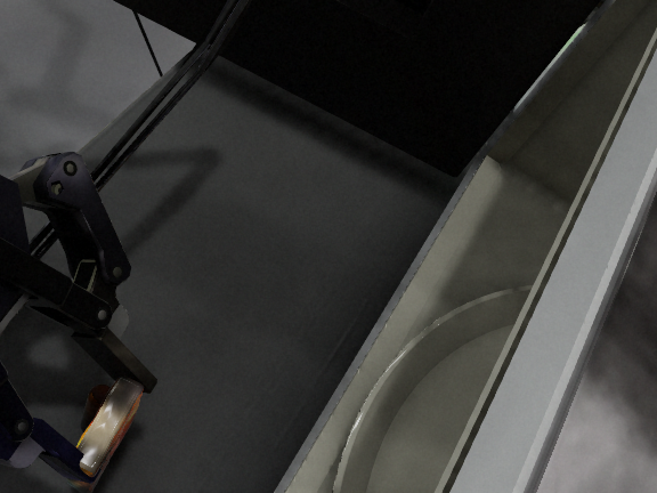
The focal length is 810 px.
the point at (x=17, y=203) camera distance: 311 mm
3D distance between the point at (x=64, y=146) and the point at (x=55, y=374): 1103 mm
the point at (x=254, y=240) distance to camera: 481 mm
